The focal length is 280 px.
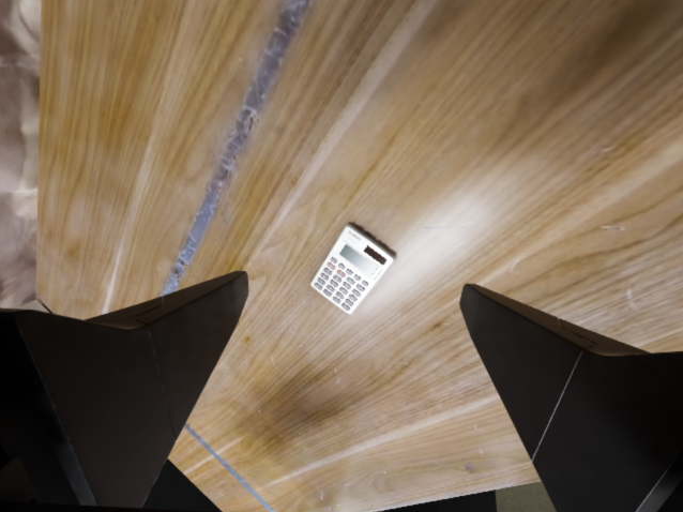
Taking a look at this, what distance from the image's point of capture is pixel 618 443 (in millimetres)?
55

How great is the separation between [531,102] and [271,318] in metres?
0.330

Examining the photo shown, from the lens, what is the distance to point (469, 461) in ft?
1.067

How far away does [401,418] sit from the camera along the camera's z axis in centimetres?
34.0

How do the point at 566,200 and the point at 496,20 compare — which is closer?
the point at 496,20

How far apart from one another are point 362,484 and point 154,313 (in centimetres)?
49.5

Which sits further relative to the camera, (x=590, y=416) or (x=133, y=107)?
(x=133, y=107)

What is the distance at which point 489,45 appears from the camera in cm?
18.1

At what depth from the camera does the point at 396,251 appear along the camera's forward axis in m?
0.259

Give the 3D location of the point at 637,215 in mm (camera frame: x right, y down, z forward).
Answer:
(196, -26, 186)

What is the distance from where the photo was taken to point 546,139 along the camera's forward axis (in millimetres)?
188

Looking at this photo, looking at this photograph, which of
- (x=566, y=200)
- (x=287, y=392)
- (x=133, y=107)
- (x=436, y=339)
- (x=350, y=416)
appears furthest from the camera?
(x=287, y=392)

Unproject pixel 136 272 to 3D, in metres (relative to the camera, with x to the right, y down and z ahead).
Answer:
(-0.317, 0.026, 0.434)

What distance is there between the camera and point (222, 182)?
0.999 feet

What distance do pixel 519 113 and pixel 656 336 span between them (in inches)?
7.64

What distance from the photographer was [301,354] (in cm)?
36.3

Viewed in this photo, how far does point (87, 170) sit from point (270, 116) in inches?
12.24
